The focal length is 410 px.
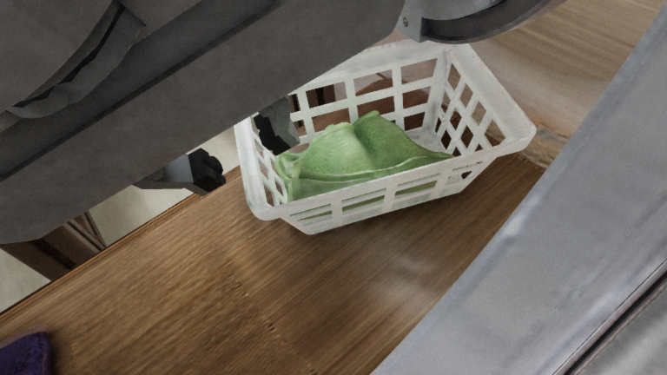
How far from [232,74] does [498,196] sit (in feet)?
0.607

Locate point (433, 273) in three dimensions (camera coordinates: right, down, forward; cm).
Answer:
(5.7, 4.8, 23.2)

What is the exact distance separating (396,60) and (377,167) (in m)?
0.069

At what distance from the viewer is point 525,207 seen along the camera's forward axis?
11.5cm

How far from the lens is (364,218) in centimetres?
25.5

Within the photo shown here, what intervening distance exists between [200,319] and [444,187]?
159mm

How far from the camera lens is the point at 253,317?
22.8 centimetres

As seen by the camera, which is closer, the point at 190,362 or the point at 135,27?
the point at 135,27

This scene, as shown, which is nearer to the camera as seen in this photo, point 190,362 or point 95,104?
point 95,104

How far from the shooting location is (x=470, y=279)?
121 mm

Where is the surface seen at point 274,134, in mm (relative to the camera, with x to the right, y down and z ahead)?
(-29, -25, 200)

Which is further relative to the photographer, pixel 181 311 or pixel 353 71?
pixel 353 71

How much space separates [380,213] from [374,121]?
6.2cm

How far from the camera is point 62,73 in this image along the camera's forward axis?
10.8cm

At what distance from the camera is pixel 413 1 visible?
19.5cm

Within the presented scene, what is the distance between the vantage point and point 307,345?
0.707 feet

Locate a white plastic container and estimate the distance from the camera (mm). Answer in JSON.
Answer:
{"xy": [403, 54], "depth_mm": 264}

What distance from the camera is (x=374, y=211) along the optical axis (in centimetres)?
25.8
